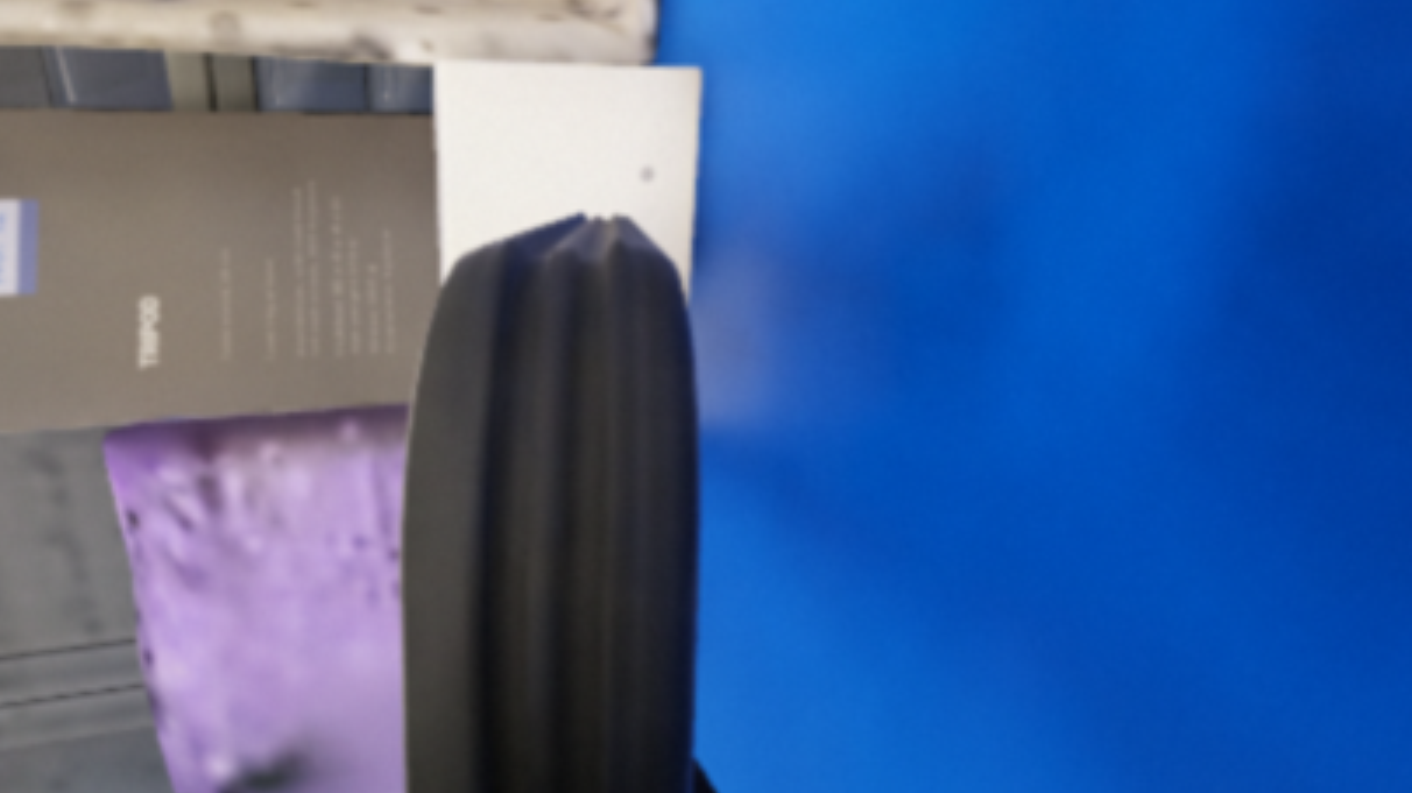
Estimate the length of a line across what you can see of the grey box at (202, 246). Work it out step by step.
Actual size ≈ 13.6 cm
Opposite edges: (202, 111), (202, 418)
Size in the image = 418 - 111 = 307 px
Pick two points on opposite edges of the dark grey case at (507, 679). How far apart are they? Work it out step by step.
Actual size ≈ 2.1 cm
Opposite edges: (402, 679), (695, 679)
Size in the image = 695 - 402 = 293 px
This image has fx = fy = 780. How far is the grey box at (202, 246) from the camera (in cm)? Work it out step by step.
Depth = focal length × actual size / size in the image = 780 × 13.6 / 307 = 34.6 cm
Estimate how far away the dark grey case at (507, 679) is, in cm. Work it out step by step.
Depth = focal length × actual size / size in the image = 780 × 2.1 / 293 = 5.6 cm
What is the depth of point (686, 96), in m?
0.274
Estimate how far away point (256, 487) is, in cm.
36.9
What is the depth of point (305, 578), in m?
0.375
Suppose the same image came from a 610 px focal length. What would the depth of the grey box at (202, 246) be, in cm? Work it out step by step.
Depth = focal length × actual size / size in the image = 610 × 13.6 / 307 = 27.0 cm
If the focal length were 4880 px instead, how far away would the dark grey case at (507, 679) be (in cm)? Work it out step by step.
Depth = focal length × actual size / size in the image = 4880 × 2.1 / 293 = 35.0 cm
